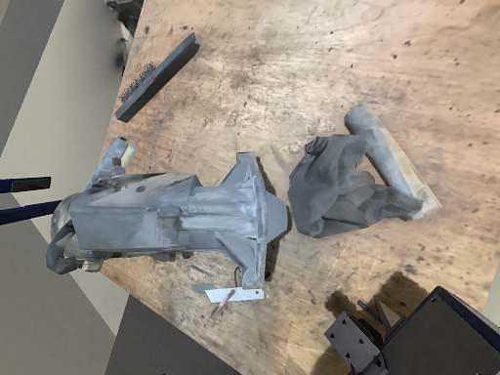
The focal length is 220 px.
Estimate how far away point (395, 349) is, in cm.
15.5
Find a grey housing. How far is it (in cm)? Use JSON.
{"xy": [135, 202], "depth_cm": 21.9}
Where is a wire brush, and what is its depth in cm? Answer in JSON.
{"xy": [148, 89], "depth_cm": 42.3}
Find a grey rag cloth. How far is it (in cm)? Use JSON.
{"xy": [351, 206], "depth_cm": 26.7}
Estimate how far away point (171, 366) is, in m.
0.504
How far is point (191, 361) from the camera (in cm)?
48.5
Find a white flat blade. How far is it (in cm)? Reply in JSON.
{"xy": [221, 296], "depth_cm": 34.6}
